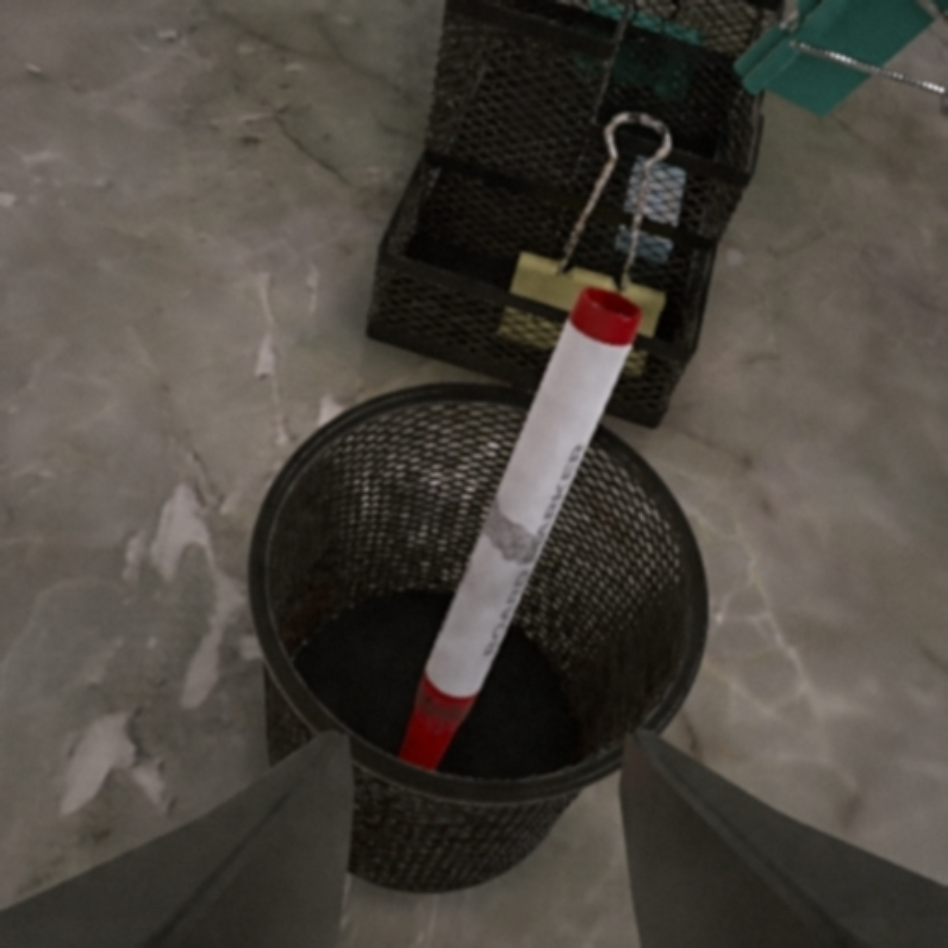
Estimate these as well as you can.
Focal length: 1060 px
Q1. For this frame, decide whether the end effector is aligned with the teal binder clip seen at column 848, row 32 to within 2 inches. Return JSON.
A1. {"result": false}

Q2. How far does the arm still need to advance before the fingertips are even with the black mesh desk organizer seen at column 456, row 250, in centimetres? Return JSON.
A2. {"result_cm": 26.9}

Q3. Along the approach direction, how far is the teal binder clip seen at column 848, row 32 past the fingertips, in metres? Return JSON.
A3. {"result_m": 0.155}

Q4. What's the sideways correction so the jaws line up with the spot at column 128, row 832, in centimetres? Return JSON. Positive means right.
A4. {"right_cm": -8.6}

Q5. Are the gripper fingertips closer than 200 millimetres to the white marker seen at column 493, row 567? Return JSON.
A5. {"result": true}

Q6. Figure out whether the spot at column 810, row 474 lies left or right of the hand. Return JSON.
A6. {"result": "right"}

